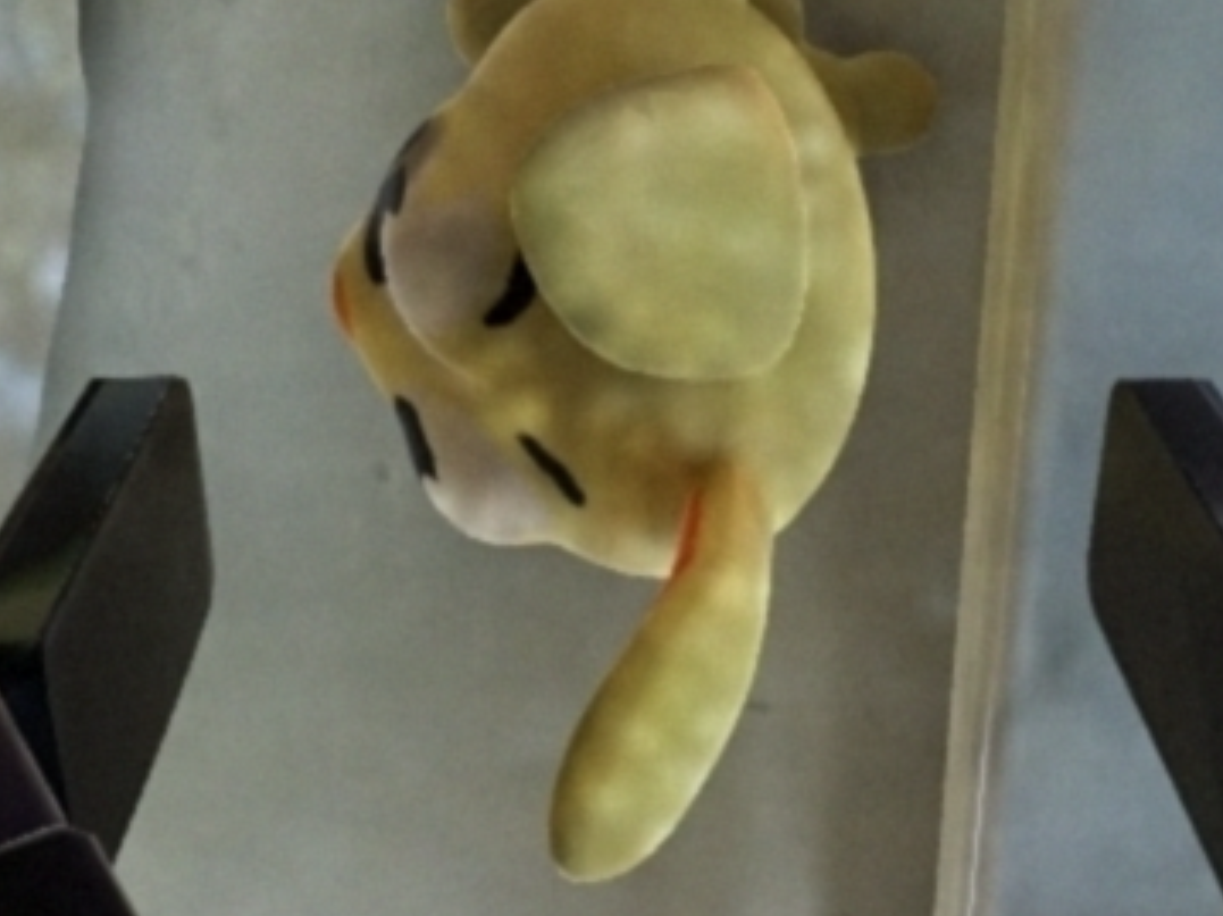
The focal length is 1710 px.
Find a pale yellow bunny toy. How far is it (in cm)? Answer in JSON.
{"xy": [621, 352], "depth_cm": 10.9}
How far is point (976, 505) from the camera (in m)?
0.190
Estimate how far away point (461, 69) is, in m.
0.234
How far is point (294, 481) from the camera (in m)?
0.259
